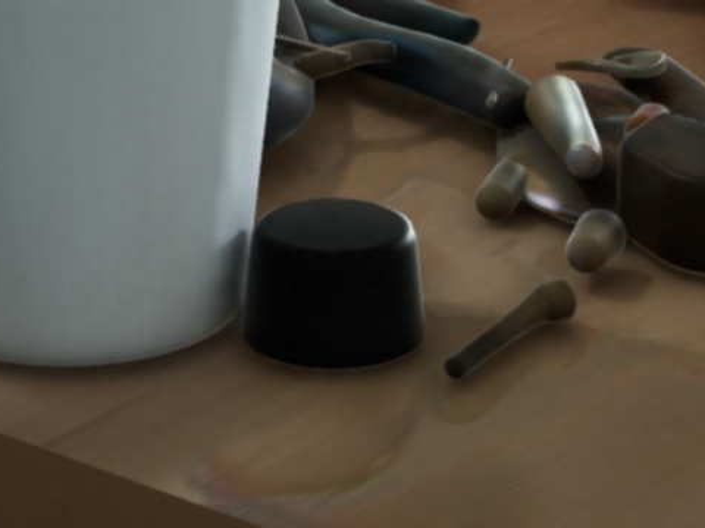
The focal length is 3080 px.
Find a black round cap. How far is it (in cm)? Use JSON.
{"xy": [340, 317], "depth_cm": 47.5}
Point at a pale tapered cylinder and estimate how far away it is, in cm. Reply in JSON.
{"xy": [566, 119], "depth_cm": 54.5}
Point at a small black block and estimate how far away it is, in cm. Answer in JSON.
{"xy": [661, 162], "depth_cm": 51.4}
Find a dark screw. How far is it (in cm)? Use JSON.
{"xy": [517, 321], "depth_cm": 48.6}
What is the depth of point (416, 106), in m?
0.592
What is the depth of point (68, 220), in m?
0.465
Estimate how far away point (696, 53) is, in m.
0.622
